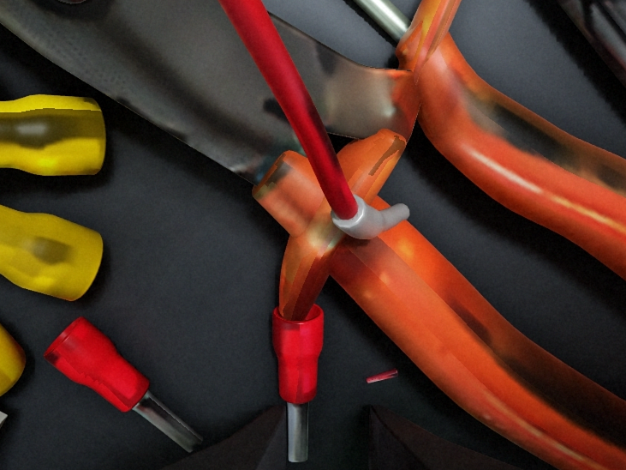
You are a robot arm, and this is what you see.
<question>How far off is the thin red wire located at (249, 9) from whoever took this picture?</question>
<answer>0.052 metres</answer>
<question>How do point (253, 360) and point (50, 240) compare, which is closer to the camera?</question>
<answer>Point (50, 240)</answer>
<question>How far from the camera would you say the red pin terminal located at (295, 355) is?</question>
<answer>0.114 metres</answer>
